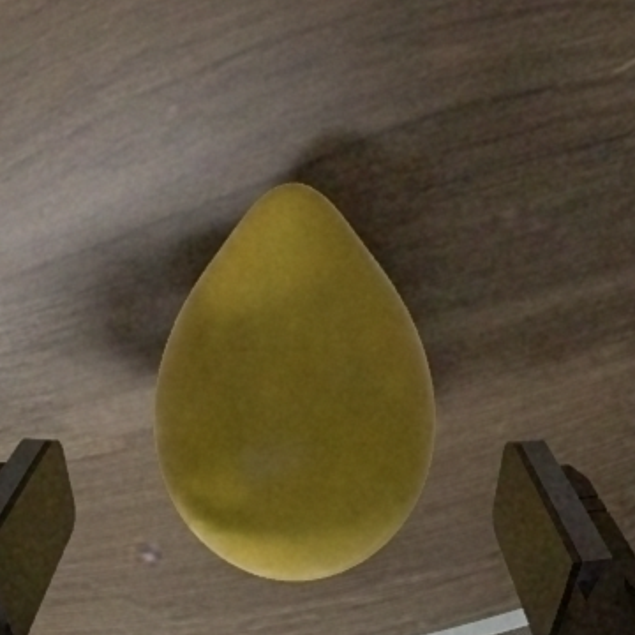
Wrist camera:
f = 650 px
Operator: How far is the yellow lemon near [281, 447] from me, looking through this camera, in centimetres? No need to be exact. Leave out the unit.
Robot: 11
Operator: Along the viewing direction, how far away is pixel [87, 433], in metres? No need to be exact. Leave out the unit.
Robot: 0.17
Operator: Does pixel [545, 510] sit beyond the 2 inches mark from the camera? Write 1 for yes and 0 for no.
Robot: 1
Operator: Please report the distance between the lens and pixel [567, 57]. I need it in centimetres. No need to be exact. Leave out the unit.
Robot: 14
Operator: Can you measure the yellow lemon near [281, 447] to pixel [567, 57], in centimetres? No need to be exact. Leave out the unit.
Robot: 11
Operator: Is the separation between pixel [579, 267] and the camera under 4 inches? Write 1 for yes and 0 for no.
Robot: 0
